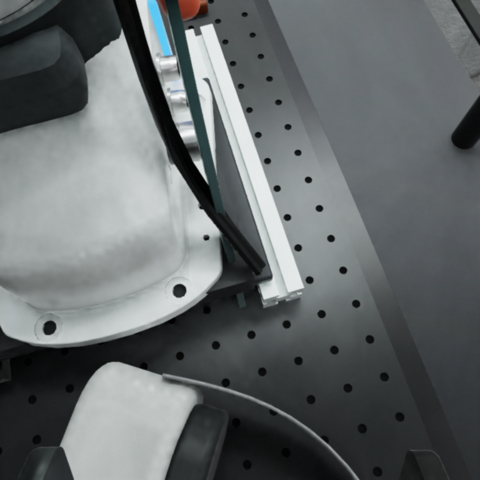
I want to touch the surface at (17, 76). How should I move, in my own frame?
left: 84 millimetres, up: 77 millimetres and forward: 97 millimetres
How far do you have to raise or lower the gripper, in its own frame, to point straight at the surface at (4, 441)?
down: 149 millimetres
How much space is there between your fingertips and the headset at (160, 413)?
106 millimetres
What's the straight-line gap from fingertip to the surface at (439, 407)?
224 millimetres
Am I to the right of the surface at (4, 441), meaning I should slide left?
yes
